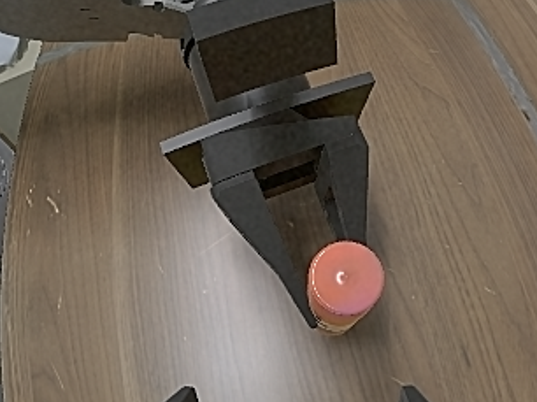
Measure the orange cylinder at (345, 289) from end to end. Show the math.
Real span ≈ 2.9 cm
Edge pixels: (345, 242), (345, 323)
Span in pixels = 323 − 242 = 81 px
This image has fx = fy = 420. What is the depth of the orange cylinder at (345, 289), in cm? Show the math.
Depth = focal length × real span / span in pixels = 420 × 2.9 / 81 = 15.0 cm
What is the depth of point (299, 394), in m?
0.247
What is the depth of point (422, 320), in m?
0.266
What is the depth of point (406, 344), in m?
0.260
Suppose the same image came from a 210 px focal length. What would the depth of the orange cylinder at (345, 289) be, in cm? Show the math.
Depth = focal length × real span / span in pixels = 210 × 2.9 / 81 = 7.5 cm
